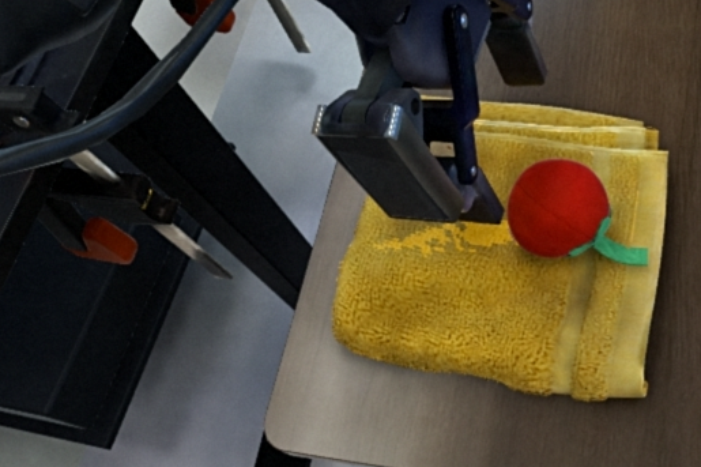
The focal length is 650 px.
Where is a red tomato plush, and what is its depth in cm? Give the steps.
Location: (539, 211)
Opposite edges: (575, 255), (583, 164)
Size in the image = √((583 − 575)² + (255 − 164)²) = 91 px
True size ≈ 4.7 cm
Depth = focal length × true size / size in the image = 650 × 4.7 / 91 = 33.6 cm
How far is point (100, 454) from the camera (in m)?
1.106
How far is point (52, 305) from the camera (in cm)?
94.3
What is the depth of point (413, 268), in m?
0.356
